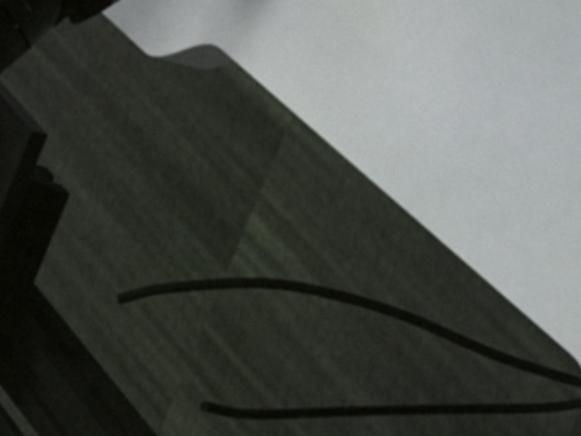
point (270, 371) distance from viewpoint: 2.9 m
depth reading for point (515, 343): 2.6 m
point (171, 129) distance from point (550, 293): 1.8 m
